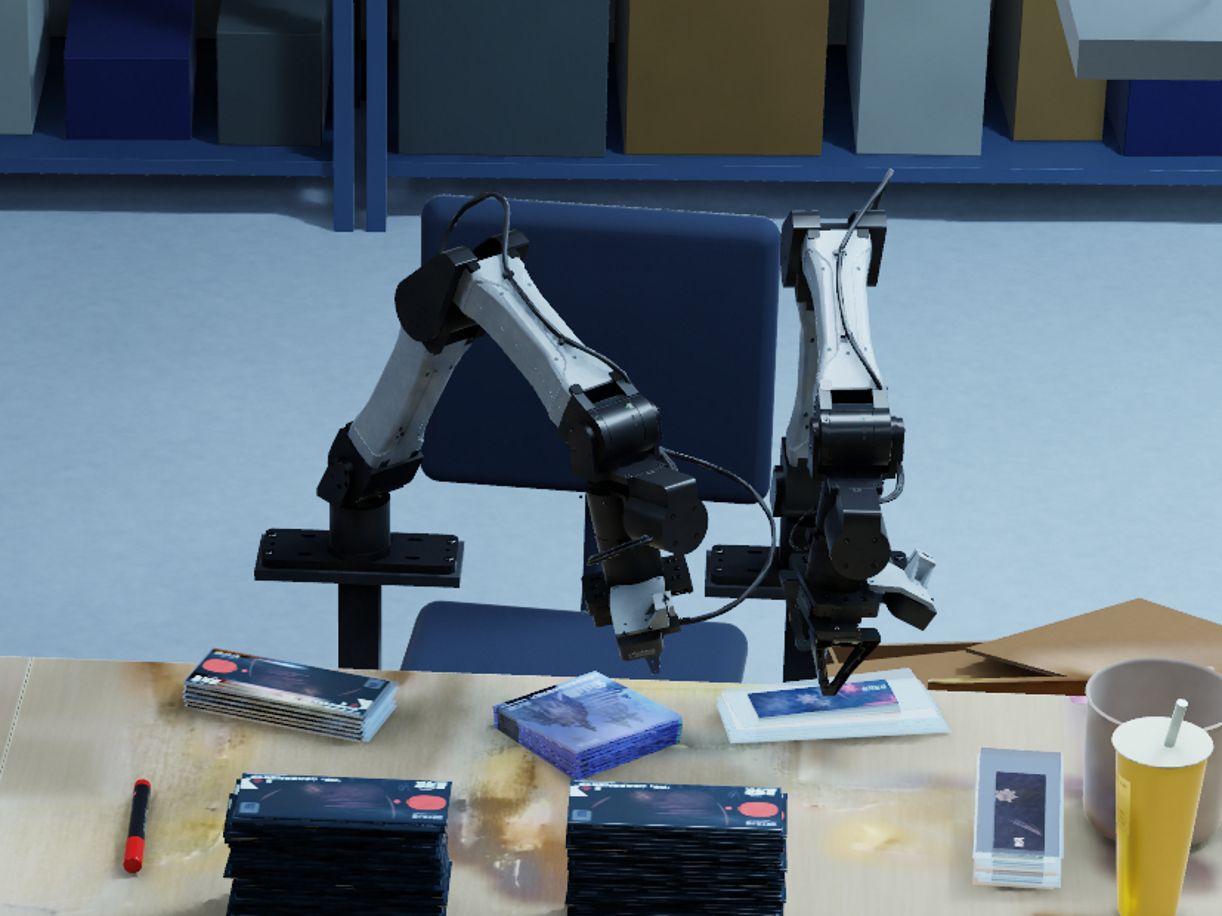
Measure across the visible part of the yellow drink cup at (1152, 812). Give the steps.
True size ≈ 7.2 cm
Opposite edges: (1115, 814), (1196, 811)
Size in the image = sqrt((1196 - 1115)^2 + (814 - 811)^2) = 81 px
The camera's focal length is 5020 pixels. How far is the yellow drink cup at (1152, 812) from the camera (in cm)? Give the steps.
Distance from the camera = focal length * true size / size in the image = 5020 * 7.2 / 81 = 446.2 cm
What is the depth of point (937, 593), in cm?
665.2
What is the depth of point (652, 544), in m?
4.689
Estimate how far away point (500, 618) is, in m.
5.663
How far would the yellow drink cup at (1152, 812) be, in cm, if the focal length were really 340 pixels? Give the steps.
Distance from the camera = focal length * true size / size in the image = 340 * 7.2 / 81 = 30.2 cm
